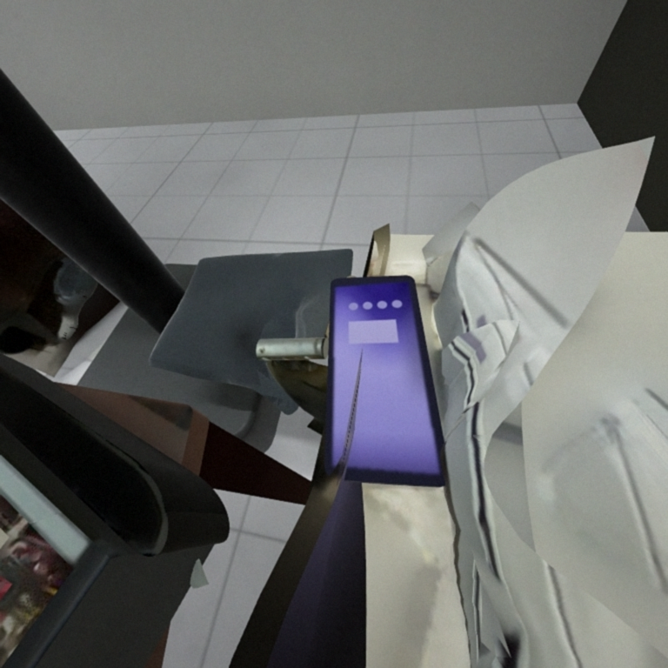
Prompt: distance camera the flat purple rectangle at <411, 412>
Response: Around 19.6 centimeters.

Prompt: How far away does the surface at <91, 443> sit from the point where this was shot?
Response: Around 10.5 centimeters.

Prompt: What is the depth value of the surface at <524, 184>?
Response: Around 13.9 centimeters.

